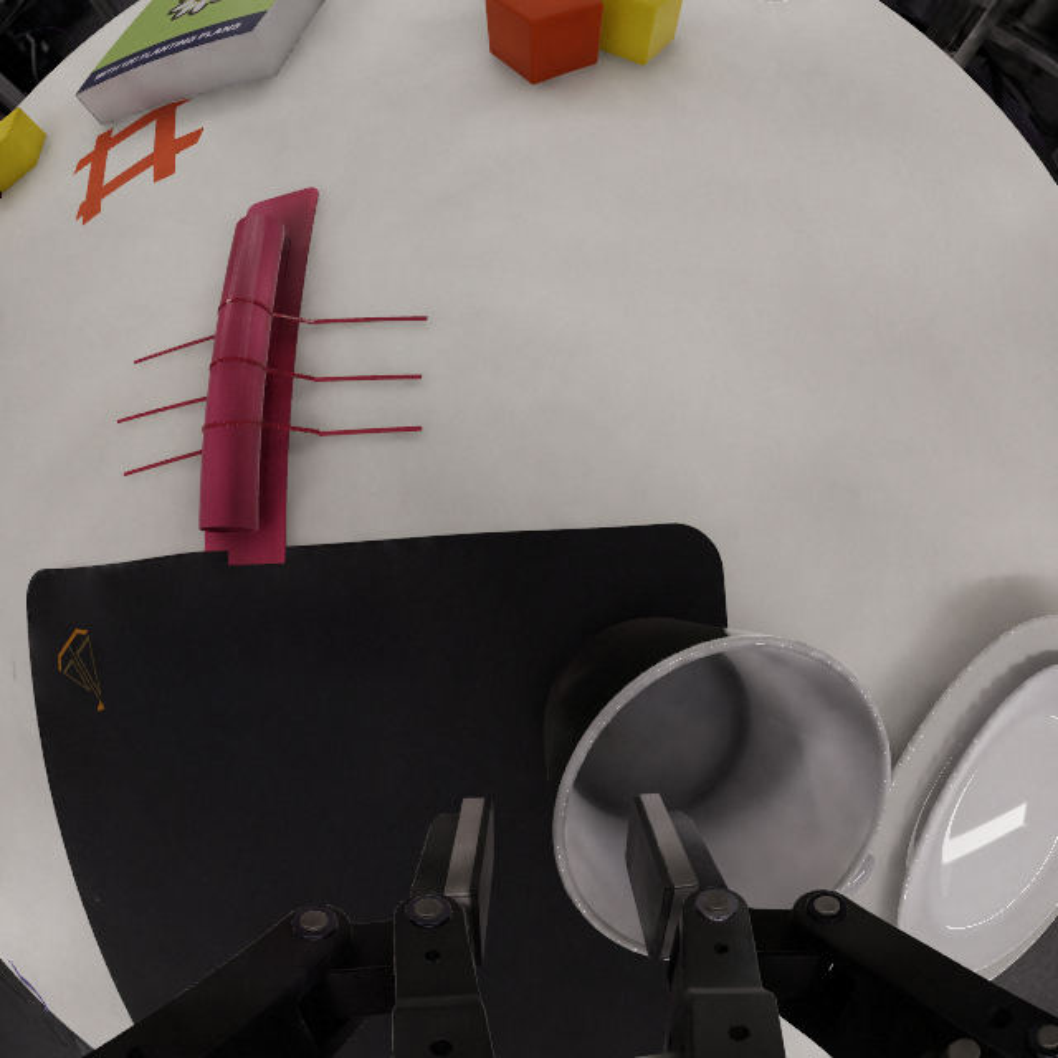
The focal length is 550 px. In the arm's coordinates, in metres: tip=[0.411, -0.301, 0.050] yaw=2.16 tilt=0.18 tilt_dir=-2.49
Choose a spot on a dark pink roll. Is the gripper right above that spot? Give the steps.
Dark pink roll: at (253, 465)
Going straight down, the gripper lands at: (550, 732)
Gap right in the image ~ -0.123 m
Gap up in the image ~ 0.107 m
Image right, in the arm's axes = (cos(yaw), sin(yaw)) = (cos(2.16), sin(2.16)) = (-0.556, 0.831)
Image up, in the arm's axes = (-sin(yaw), cos(yaw)) = (-0.831, -0.556)
Move = gap right * image right + gap up * image up = -0.123 * (-0.556, 0.831) + 0.107 * (-0.831, -0.556) = (-0.021, -0.162) m
Target = tip + move = (0.411, -0.301) + (-0.021, -0.162) = (0.390, -0.463) m
Distance to move = sqrt((-0.021)**2 + (-0.162)**2) = 0.163 m
Lined up (within 0.02 m)? 0.163 >= 0.02, so no
